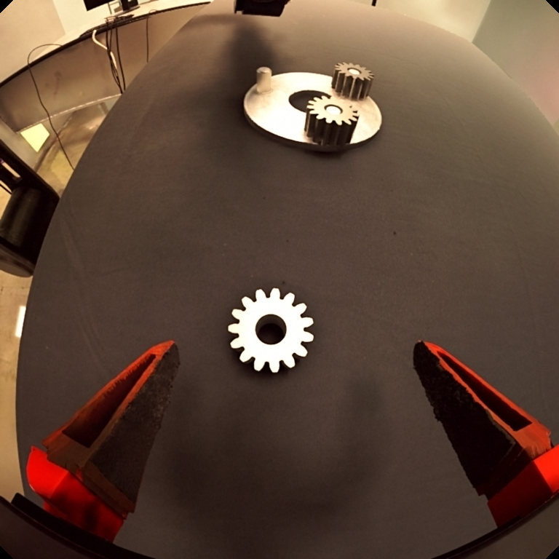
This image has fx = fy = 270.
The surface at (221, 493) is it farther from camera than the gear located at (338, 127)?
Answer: No
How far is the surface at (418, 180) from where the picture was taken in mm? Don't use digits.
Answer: One hundred ninety-nine millimetres
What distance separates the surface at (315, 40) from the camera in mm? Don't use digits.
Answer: Three hundred six millimetres
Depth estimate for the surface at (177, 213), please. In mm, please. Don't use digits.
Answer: One hundred seventy-eight millimetres
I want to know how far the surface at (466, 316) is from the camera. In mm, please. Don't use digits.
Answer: One hundred fifty-nine millimetres
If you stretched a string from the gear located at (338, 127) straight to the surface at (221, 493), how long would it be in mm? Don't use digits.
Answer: Two hundred fifty-five millimetres
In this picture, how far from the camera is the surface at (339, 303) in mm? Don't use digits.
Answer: One hundred sixty millimetres
